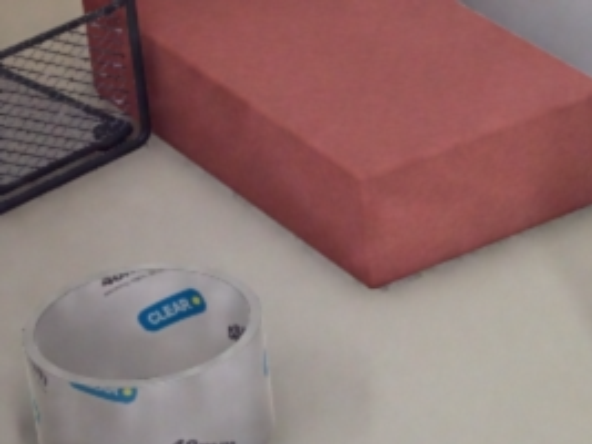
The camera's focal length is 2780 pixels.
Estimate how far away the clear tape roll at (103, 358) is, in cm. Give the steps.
Real size: about 8.4 cm
Opposite edges: (31, 393), (268, 367)
Size in the image = sqrt((268 - 31)^2 + (393 - 367)^2) = 238 px
Depth = focal length * real size / size in the image = 2780 * 8.4 / 238 = 98.1 cm
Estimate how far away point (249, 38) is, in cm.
118.5
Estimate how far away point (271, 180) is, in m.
1.14
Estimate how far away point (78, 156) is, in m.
1.20
